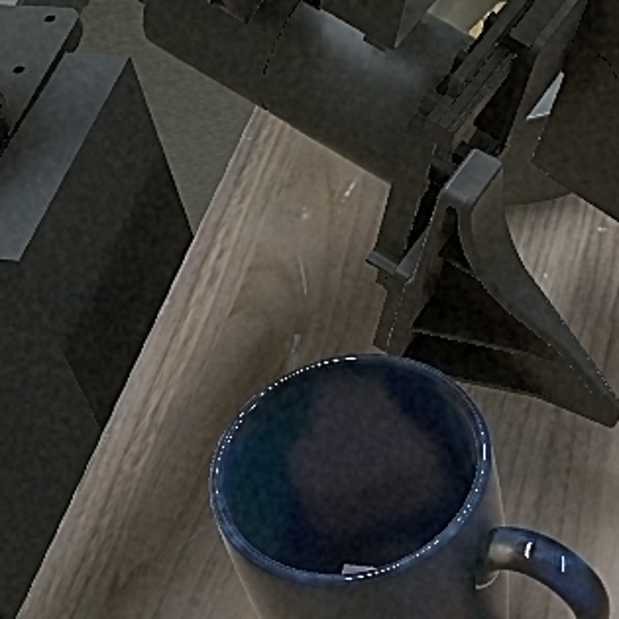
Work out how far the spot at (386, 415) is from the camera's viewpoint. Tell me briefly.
Looks like 0.475 metres.
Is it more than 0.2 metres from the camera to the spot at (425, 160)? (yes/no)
Yes.
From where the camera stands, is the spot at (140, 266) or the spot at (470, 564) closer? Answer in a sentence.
I'd say the spot at (470, 564).
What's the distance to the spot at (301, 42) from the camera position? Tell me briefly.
Roughly 0.492 metres.
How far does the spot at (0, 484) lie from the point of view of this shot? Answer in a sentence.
It's about 0.838 metres away.
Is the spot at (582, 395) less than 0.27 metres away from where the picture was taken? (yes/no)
No.
